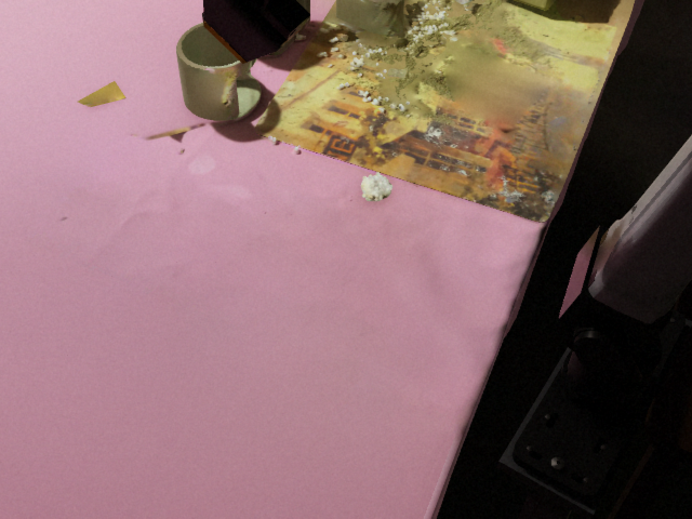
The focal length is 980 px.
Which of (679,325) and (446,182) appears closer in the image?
(679,325)

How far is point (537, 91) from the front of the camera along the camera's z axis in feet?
3.416

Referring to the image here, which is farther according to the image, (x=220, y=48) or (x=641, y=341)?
(x=220, y=48)

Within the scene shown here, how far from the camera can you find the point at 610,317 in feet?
2.258

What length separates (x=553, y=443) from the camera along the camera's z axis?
2.526 feet

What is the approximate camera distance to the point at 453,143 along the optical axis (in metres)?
0.993

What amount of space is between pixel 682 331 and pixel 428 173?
0.280 meters

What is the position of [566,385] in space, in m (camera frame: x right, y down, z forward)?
(0.176, 0.101, 0.792)

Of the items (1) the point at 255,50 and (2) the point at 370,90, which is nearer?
(1) the point at 255,50

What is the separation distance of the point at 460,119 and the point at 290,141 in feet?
0.580

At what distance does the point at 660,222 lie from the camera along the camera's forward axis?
0.615 m

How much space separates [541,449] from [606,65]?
19.08 inches

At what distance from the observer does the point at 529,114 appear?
1020mm

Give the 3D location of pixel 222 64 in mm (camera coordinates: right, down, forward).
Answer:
(-131, -206, 1036)

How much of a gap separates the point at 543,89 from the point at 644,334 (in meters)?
0.424

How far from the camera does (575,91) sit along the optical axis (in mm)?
1042

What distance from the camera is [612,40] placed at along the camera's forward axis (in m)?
1.093
